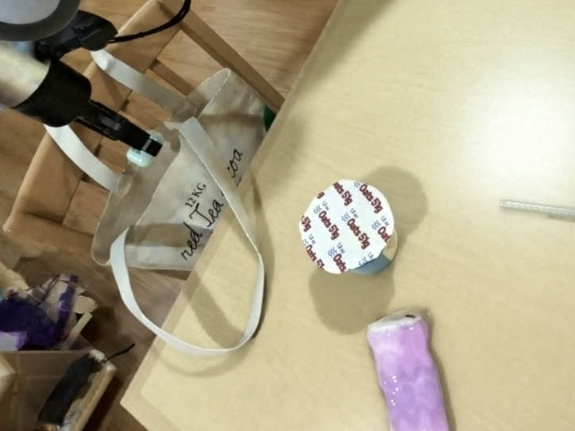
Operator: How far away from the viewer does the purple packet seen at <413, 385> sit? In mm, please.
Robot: 364 millimetres.
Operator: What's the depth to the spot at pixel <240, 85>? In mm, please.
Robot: 632 millimetres.
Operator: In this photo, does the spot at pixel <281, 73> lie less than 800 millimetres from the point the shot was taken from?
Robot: No.
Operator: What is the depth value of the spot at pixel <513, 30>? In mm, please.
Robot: 436 millimetres.
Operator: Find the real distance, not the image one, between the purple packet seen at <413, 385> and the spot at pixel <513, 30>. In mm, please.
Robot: 449 millimetres.
